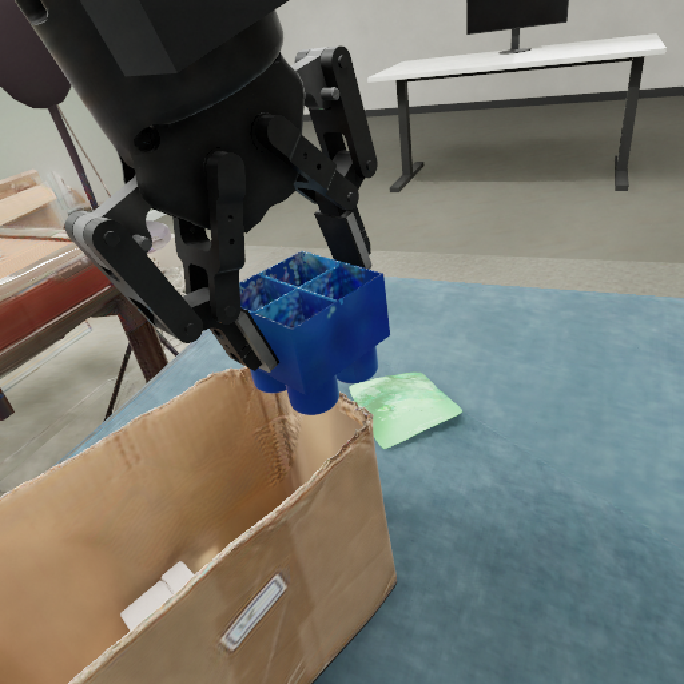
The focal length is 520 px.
From the lens, the green packet @ (x=406, y=400) is about 54 cm away.
From where the picture was taken, the blue square block @ (x=317, y=331) is about 24 cm away.
The range from the camera to the spot at pixel (x=3, y=450) is 181 cm.
